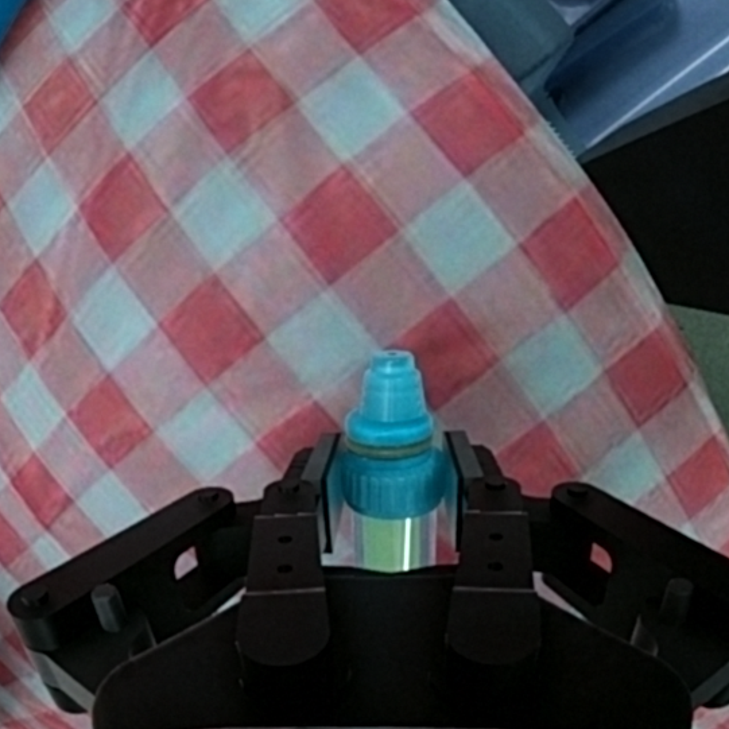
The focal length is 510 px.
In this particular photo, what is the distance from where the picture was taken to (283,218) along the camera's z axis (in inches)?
6.91

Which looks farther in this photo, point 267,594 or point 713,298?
point 713,298

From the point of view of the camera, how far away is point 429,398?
18.7 centimetres

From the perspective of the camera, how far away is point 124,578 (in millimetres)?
80

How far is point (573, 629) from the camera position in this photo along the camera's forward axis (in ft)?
0.210

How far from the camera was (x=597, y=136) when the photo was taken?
1.587 ft

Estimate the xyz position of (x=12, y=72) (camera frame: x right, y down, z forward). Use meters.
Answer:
(-0.164, -0.130, 0.165)

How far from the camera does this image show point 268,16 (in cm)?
15.9

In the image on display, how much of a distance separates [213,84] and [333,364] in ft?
0.383

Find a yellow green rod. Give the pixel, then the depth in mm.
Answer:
(377, 444), 133 mm

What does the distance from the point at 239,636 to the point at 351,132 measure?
0.162m

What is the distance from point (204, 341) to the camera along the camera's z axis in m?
0.186

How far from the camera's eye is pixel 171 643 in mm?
65

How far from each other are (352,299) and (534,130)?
3.65 inches

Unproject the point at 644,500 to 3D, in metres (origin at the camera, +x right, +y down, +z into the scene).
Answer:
(0.122, 0.061, 0.193)

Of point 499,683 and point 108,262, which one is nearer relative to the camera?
point 499,683

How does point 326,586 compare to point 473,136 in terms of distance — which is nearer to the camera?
point 326,586

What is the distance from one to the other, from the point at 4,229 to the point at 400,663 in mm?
226
